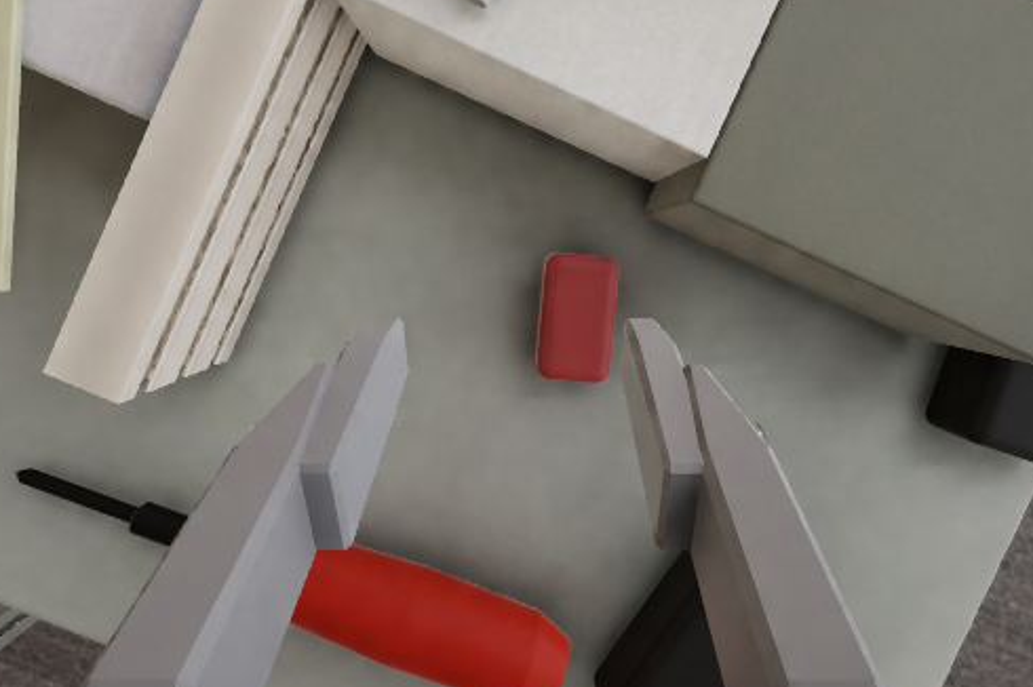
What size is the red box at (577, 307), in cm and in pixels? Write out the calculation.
True size ≈ 4.4 cm
Edge pixels: (570, 381), (582, 255)
Size in the image = √((582 - 570)² + (381 - 255)²) = 127 px
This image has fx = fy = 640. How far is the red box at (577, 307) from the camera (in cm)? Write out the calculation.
Distance = focal length · true size / size in the image = 640 · 4.4 / 127 = 22.2 cm
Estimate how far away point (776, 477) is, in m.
0.093
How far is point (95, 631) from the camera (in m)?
0.252
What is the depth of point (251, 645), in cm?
8.0
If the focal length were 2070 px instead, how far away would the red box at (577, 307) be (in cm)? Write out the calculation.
Distance = focal length · true size / size in the image = 2070 · 4.4 / 127 = 71.7 cm
